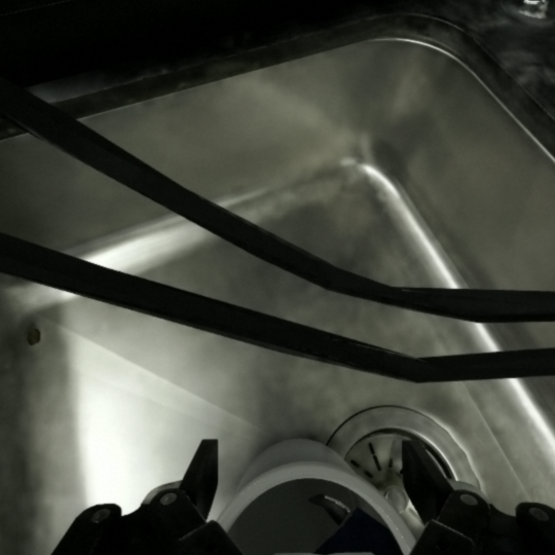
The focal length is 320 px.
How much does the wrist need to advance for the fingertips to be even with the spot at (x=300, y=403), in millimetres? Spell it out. eighty-one millimetres
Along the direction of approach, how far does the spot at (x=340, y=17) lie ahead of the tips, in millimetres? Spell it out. seventeen millimetres
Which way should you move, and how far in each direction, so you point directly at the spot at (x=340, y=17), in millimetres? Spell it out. right by twenty-one millimetres, then up by two hundred forty-two millimetres
